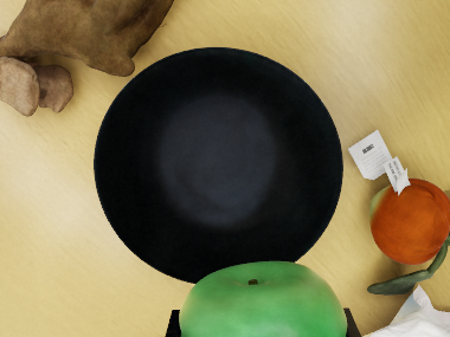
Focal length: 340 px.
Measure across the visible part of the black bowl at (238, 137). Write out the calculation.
Actual span ≈ 17.3 cm
Opposite edges: (95, 187), (338, 135)
Span in pixels = √((338 - 95)² + (187 - 135)²) = 249 px
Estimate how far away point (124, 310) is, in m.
0.349
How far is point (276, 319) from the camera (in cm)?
12.4
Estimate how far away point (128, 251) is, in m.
0.321
